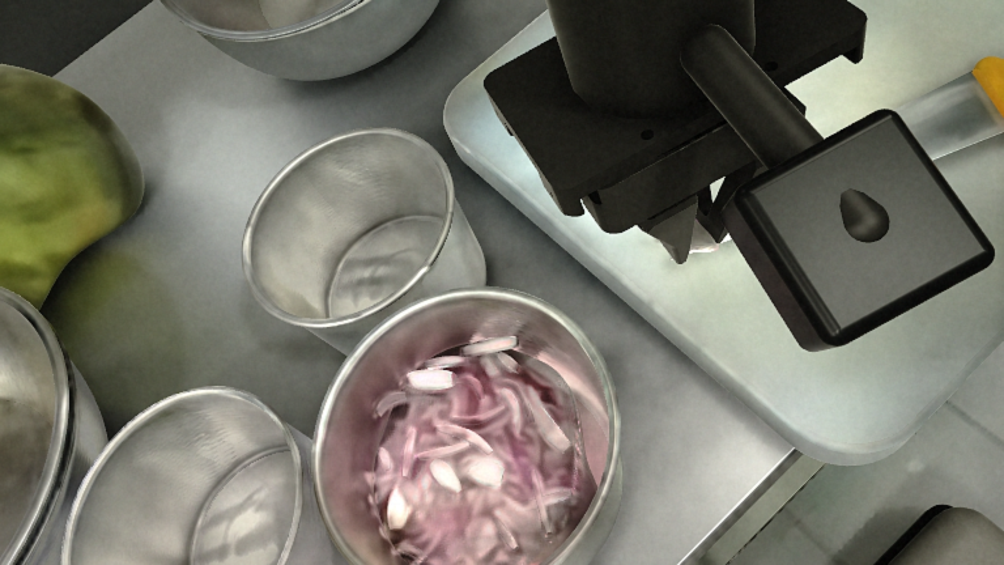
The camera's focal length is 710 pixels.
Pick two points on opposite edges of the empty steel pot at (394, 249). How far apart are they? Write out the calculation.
Actual size ≈ 12.2 cm
Edges: (249, 290), (453, 188)
Size in pixels = √((453 − 249)² + (290 − 188)²) = 228 px
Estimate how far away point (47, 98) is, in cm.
50.1
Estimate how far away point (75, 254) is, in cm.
54.0
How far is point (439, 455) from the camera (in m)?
0.331
